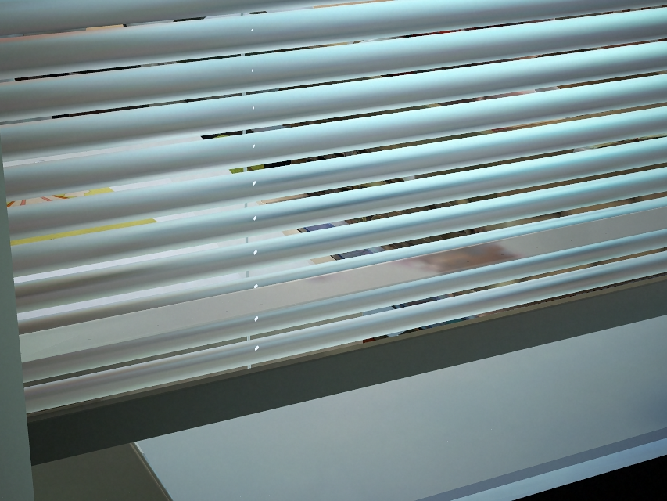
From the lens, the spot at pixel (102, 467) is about 25.3 in away.
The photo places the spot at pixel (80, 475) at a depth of 25.0 in.
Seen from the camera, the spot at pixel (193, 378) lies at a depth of 29.0 in.
